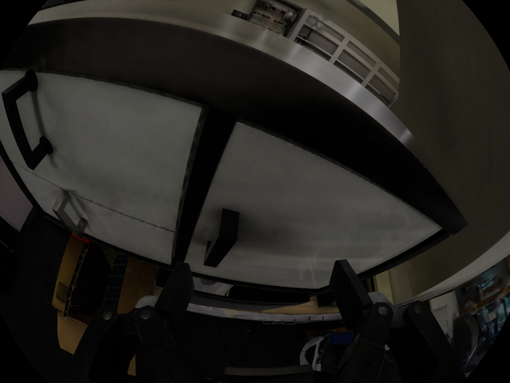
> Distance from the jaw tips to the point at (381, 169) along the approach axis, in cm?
About 1.4 centimetres
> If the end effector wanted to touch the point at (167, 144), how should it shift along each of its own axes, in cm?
Left 6.3 centimetres / up 7.4 centimetres / forward 2.3 centimetres
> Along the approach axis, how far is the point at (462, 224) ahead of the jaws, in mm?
About 48 millimetres
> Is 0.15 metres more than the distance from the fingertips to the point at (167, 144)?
Yep
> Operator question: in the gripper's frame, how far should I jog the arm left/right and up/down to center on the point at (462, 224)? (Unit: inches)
Right 12.3 inches / down 0.7 inches
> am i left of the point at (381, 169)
Yep
